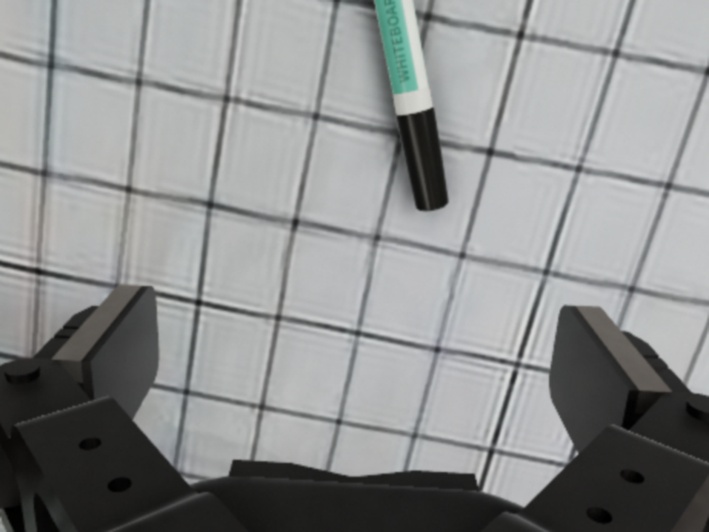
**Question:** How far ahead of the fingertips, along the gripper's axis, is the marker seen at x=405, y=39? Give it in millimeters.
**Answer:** around 139 mm

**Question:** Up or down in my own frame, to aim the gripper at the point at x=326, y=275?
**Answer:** down

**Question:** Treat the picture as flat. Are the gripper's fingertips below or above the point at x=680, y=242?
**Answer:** below

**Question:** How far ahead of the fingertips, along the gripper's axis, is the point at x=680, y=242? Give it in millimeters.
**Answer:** around 154 mm

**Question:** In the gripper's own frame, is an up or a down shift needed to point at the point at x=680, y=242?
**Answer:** down

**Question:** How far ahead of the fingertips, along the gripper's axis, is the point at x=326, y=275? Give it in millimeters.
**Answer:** around 152 mm

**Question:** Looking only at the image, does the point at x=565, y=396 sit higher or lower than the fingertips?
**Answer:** lower

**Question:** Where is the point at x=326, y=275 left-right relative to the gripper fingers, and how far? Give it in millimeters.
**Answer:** 12 mm to the left

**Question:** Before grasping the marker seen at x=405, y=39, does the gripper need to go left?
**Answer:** no

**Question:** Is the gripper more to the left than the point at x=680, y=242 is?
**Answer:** yes

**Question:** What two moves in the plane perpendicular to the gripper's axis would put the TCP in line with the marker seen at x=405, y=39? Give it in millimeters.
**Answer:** 18 mm to the right, then 57 mm up

